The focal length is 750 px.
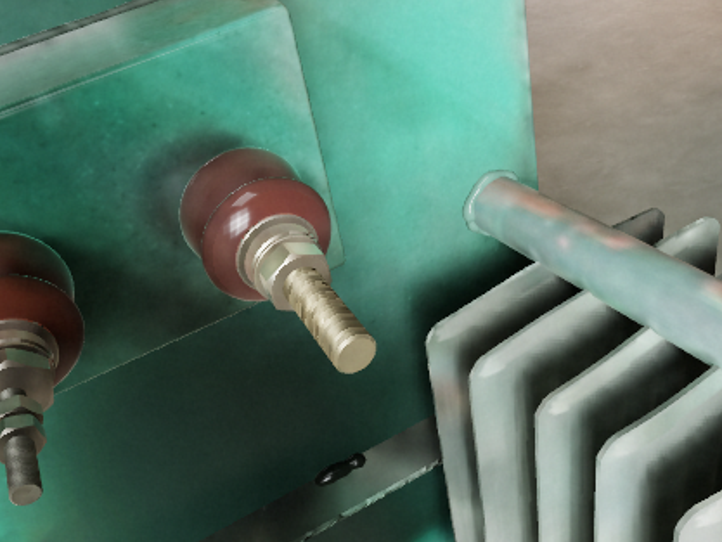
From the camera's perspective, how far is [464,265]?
630 millimetres

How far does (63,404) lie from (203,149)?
23.2 cm

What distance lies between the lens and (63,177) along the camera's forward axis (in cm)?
36.1

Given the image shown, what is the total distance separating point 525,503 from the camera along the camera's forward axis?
0.593 m

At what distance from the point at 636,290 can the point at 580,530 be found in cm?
18.4

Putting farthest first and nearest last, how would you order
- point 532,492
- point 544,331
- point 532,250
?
point 532,492 → point 532,250 → point 544,331

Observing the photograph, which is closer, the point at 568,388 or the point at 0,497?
the point at 568,388

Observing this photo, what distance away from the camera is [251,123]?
395 mm

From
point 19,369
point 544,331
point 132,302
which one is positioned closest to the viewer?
point 19,369

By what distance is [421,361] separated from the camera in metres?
0.662

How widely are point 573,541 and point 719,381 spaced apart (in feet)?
0.566

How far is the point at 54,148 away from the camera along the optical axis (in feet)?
1.156

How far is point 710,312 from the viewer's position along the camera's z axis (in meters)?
0.436

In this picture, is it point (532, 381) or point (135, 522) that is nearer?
point (532, 381)

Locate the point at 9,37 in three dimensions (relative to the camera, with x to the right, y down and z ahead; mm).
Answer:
(-188, -125, 385)

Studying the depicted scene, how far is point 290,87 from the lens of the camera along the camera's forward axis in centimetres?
39.5

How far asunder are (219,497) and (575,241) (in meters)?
0.354

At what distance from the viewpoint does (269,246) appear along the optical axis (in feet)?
1.143

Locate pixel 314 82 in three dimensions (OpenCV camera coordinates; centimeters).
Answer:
(-3.1, -12.4, 48.2)

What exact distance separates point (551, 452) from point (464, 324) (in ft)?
0.339

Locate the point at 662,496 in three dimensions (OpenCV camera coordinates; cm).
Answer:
(18.2, 13.5, 46.8)

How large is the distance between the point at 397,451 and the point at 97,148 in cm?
42.0

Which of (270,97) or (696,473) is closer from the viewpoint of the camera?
(270,97)
